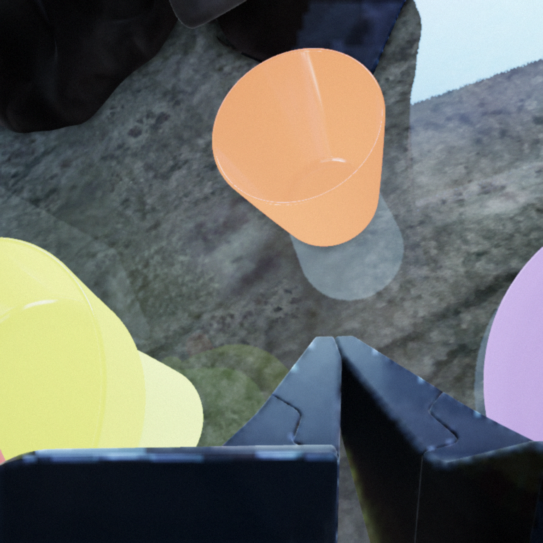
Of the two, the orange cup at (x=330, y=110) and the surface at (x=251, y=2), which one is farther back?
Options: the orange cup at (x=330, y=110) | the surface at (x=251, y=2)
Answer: the surface at (x=251, y=2)
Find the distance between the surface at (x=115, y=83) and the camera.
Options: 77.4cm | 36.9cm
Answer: 36.9cm
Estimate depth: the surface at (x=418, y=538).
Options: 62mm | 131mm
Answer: 62mm
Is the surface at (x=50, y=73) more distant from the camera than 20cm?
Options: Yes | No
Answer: Yes
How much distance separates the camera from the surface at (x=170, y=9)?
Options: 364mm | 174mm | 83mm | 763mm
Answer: 364mm
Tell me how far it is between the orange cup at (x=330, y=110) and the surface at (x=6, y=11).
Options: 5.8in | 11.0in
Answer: 11.0in
